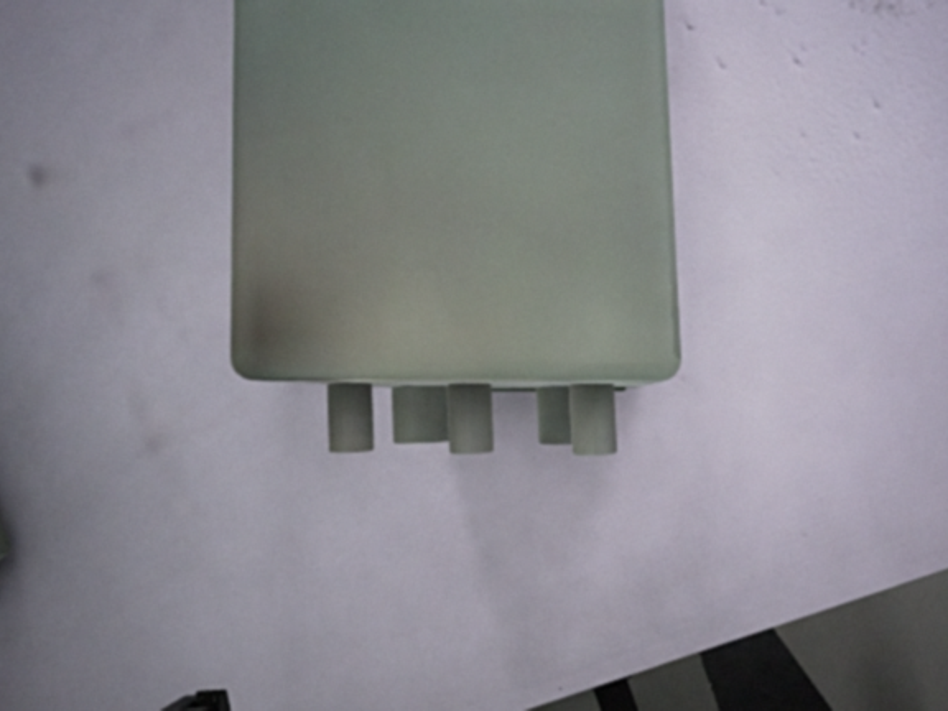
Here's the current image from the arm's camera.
Operator: Give the distance from the end effector fingertips to the grey-green box at pixel [407, 244].
Robot: 8.4cm.
Operator: Give the distance from the end effector fingertips to pixel [422, 645].
Robot: 21.2cm.
